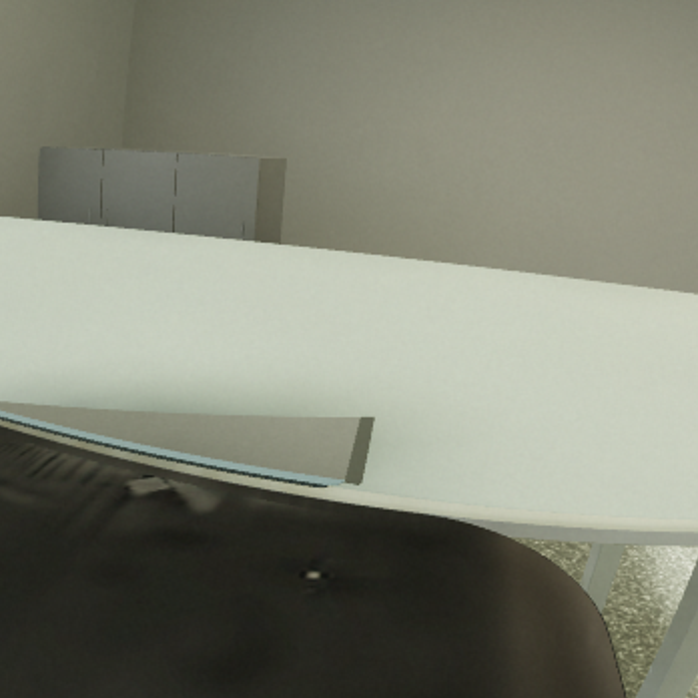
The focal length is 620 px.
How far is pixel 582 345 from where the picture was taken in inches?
25.30

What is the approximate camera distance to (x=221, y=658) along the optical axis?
0.210 m

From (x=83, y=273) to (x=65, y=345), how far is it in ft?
0.968

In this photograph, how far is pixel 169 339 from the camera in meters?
0.552

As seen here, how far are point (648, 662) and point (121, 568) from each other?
1209 mm

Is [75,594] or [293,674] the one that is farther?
[75,594]

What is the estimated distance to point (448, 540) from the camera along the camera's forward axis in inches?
11.71

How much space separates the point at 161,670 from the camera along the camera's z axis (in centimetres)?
20.0

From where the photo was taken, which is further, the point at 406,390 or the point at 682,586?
the point at 682,586

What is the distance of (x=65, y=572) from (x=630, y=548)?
155.1 centimetres

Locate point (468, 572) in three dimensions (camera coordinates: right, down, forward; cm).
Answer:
(5.4, 10.5, 27.3)

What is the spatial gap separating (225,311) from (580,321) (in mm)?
436

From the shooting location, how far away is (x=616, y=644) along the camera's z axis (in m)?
1.121

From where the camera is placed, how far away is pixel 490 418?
44.6 cm

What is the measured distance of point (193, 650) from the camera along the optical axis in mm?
212

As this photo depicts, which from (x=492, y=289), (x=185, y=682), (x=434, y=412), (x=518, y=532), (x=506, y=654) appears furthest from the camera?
(x=492, y=289)

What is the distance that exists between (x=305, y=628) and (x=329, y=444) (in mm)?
166

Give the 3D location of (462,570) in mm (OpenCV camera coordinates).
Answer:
(52, 105, 274)

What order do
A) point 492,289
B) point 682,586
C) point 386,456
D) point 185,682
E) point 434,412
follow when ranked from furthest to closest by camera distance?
point 682,586 → point 492,289 → point 434,412 → point 386,456 → point 185,682

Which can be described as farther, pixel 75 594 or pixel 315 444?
pixel 315 444

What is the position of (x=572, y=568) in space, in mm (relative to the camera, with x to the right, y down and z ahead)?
(538, 549, 1386)

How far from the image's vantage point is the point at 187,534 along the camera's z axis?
0.931 feet

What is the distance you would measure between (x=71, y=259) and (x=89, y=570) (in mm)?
701
